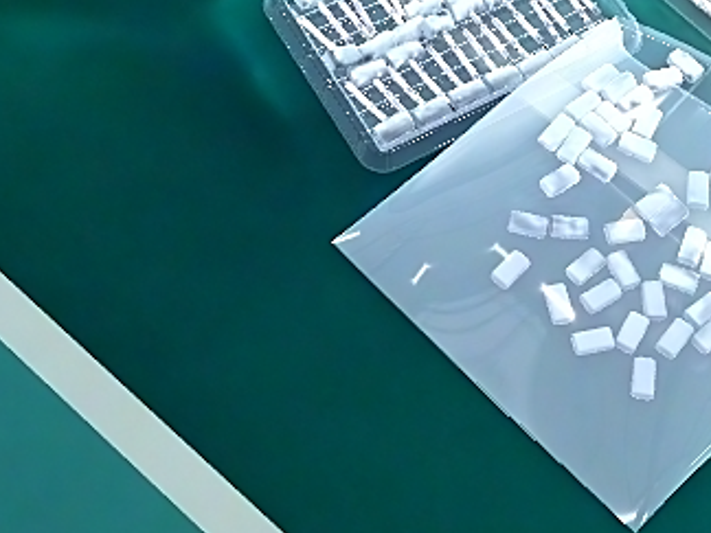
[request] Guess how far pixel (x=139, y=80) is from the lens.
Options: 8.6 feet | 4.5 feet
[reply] 4.5 feet
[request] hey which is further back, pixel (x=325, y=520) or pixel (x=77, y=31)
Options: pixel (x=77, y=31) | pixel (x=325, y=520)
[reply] pixel (x=77, y=31)
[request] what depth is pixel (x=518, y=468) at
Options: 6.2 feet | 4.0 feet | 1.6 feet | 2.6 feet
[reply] 4.0 feet
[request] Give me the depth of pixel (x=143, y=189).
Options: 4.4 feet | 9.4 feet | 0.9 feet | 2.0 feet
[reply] 4.4 feet
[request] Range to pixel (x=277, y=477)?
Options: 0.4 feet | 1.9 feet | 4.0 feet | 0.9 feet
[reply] 4.0 feet
